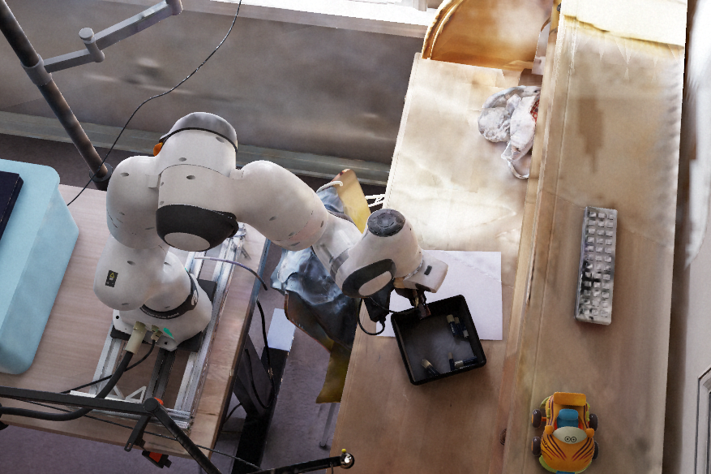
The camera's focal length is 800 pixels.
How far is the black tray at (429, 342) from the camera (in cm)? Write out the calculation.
Actual size ~ 17.1 cm
Edge pixels: (399, 351), (475, 328)
Size in pixels = sqrt((475 - 399)**2 + (351 - 328)**2) = 79 px
Distance = focal length * actual size / size in pixels = 800 * 17.1 / 79 = 173.2 cm
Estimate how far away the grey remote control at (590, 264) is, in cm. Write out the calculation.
Actual size ~ 5.8 cm
Edge pixels: (578, 263), (614, 267)
Size in pixels = sqrt((614 - 578)**2 + (267 - 263)**2) = 36 px
Distance = focal length * actual size / size in pixels = 800 * 5.8 / 36 = 128.9 cm
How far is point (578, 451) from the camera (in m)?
1.183
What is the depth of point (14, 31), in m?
1.520
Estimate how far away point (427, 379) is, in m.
1.682
